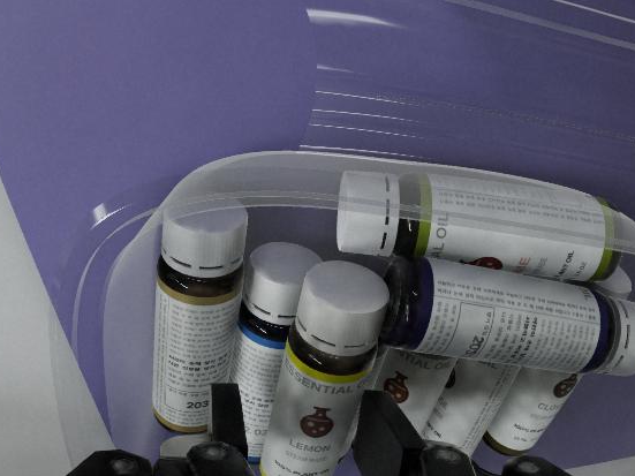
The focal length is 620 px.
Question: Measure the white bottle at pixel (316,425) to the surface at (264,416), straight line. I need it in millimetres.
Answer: 31mm

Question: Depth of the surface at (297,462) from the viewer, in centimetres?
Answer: 17.1cm

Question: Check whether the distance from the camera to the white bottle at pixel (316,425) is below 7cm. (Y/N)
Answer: N

